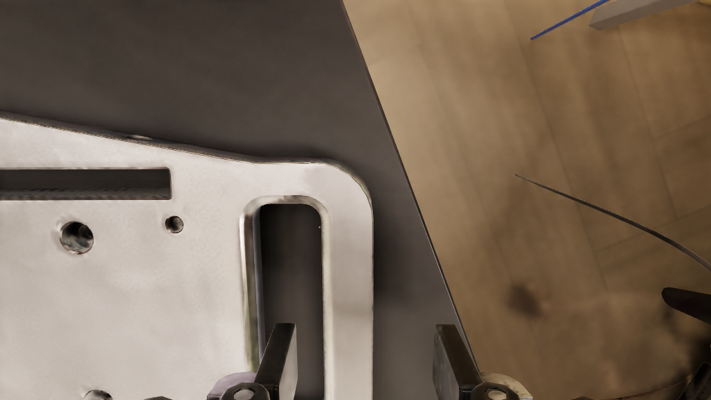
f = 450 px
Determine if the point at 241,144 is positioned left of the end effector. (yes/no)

yes

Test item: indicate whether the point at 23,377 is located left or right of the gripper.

left

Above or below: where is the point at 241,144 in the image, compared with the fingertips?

above

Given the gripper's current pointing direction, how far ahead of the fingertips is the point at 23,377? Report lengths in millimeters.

19 mm

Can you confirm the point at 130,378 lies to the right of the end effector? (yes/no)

no

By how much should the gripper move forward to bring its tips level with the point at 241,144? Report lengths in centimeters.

4.0 cm

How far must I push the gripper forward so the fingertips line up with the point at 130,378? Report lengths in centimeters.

1.9 cm

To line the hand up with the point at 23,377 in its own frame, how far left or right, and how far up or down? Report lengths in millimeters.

left: 137 mm / down: 25 mm

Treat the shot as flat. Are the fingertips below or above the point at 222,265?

below

